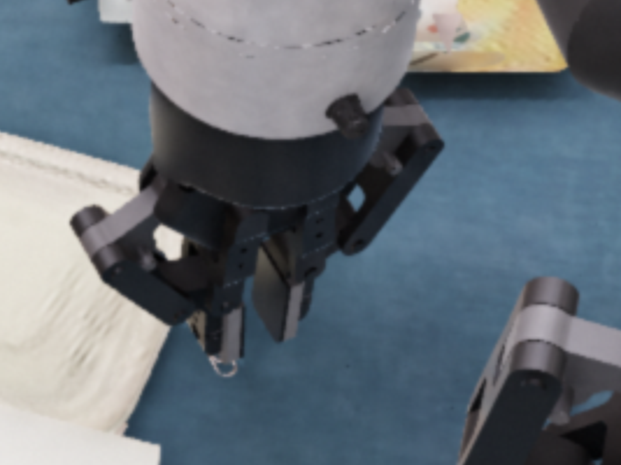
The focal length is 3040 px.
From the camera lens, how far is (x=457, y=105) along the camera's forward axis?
1189mm

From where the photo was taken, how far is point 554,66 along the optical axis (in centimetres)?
118.3

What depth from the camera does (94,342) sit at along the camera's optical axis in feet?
3.651

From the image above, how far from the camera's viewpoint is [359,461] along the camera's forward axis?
3.589ft

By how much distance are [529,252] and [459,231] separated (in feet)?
0.091

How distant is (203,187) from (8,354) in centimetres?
17.1

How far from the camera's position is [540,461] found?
2.221 ft

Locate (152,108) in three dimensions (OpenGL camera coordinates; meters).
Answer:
(-0.050, 0.039, -0.971)

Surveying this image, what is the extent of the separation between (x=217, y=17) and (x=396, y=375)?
0.265 meters

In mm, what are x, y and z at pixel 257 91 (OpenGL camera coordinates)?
(-16, 42, -905)

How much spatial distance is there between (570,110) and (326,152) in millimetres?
263

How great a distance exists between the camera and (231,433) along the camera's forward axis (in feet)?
3.599

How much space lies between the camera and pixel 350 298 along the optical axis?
3.720 feet

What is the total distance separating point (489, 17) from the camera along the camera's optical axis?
115.6 cm

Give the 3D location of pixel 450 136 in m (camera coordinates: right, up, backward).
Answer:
(0.054, 0.037, -1.180)

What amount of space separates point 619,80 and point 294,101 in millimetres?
114

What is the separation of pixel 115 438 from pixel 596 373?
0.421 meters

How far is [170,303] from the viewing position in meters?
1.027
